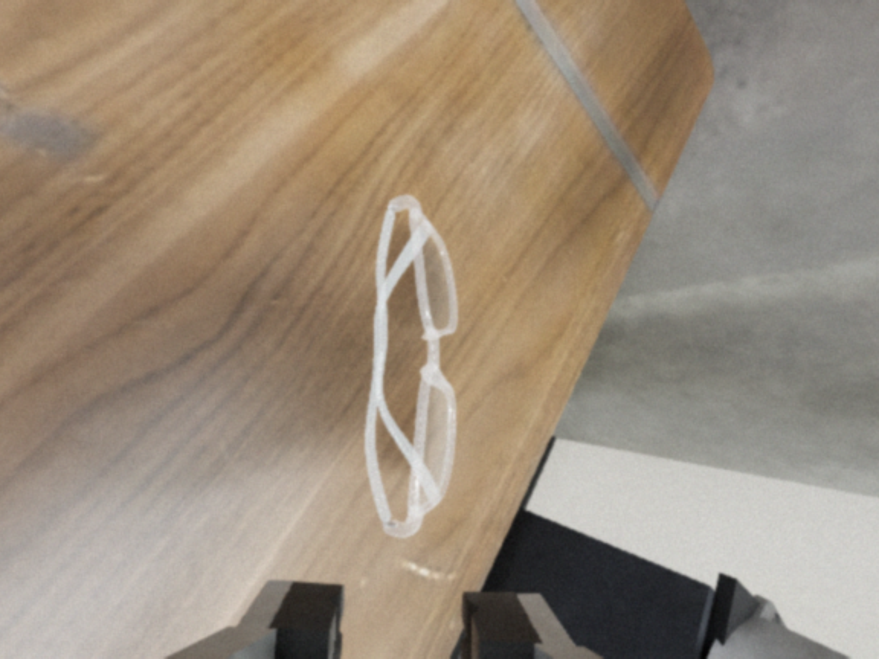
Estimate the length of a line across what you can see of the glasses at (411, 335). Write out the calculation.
Real size ≈ 13.2 cm
Opposite edges: (409, 535), (413, 198)
Apparent size = √((413 - 409)² + (535 - 198)²) = 337 px
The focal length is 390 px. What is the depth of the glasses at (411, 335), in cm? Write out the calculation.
Distance from the camera = focal length × real size / apparent size = 390 × 13.2 / 337 = 15.3 cm
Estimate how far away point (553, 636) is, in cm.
6.1
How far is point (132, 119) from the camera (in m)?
0.143
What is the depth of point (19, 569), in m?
0.118
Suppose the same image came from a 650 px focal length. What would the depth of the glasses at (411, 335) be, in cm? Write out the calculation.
Distance from the camera = focal length × real size / apparent size = 650 × 13.2 / 337 = 25.5 cm
